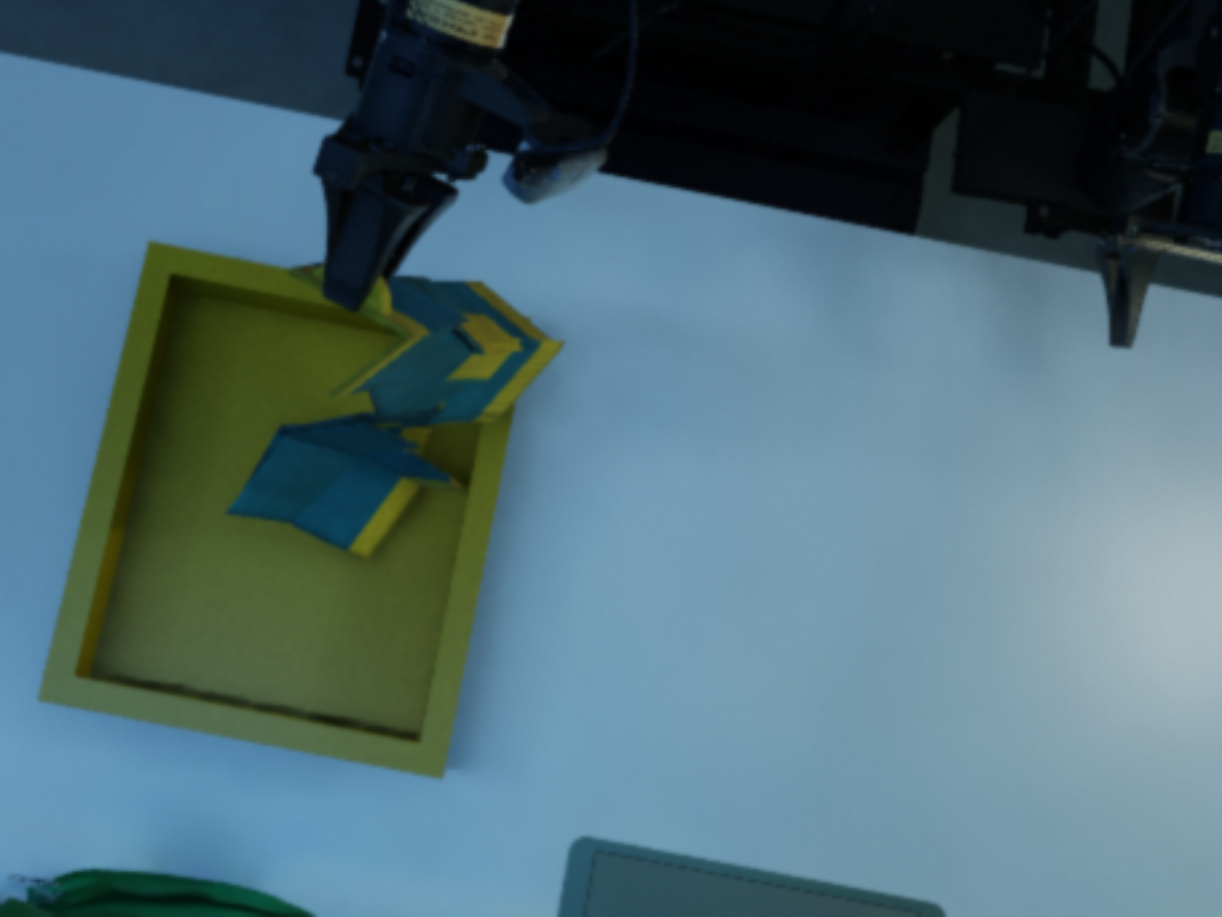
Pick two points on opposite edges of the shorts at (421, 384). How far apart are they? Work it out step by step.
Physical size ≈ 23.1 cm
Edge pixels: (319, 538), (487, 287)
Apparent size = sqrt((487 - 319)^2 + (538 - 287)^2) = 302 px
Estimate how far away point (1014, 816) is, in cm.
118.0
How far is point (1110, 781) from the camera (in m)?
1.19
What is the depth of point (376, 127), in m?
0.73
